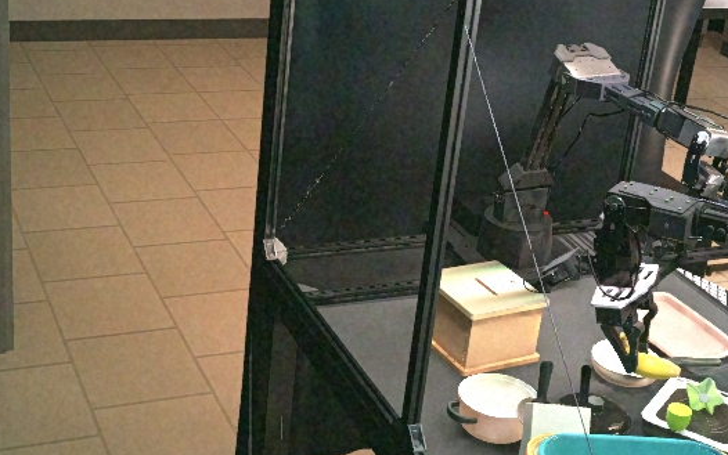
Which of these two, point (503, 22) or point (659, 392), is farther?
point (503, 22)

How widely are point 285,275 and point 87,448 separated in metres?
1.04

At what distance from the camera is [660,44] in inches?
92.13

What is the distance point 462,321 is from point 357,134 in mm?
452

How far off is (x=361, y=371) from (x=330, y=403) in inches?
24.96

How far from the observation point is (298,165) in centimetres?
213.4

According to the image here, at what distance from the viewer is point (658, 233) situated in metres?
1.45

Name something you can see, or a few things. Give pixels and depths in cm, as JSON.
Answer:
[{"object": "black-handled utensil", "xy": [544, 386], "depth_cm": 157.9}, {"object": "toy banana", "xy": [652, 368], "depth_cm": 155.8}]

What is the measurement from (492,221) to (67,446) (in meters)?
1.28

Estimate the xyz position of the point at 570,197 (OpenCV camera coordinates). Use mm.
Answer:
(417, -61, 2455)

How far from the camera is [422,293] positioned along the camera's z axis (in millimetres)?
1588

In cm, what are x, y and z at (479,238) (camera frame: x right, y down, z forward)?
(20.9, 2.0, 220.5)

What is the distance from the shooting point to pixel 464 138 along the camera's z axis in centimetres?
231.3

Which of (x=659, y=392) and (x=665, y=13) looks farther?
(x=665, y=13)

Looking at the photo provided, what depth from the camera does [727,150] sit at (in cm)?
169.3

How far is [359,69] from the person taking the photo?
209.3cm

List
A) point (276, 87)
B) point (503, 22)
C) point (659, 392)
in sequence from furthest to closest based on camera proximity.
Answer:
1. point (503, 22)
2. point (276, 87)
3. point (659, 392)

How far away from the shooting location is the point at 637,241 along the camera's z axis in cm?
148.2
